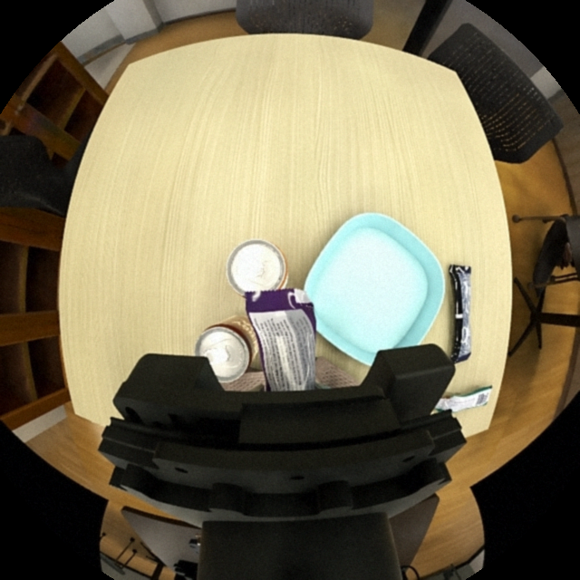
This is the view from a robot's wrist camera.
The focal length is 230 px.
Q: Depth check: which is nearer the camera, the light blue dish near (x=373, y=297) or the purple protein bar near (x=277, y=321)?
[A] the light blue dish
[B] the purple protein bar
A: [B]
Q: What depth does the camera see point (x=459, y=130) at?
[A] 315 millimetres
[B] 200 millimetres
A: [A]
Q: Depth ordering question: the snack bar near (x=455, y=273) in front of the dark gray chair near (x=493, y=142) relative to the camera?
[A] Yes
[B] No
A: [A]
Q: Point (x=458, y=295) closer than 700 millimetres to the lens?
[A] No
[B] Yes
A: [B]
